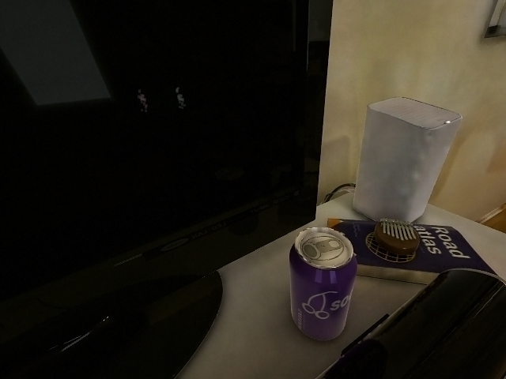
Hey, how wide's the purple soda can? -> 6 cm.
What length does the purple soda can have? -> 12 cm.
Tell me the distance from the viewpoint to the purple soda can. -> 18 cm.
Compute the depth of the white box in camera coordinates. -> 29 cm.
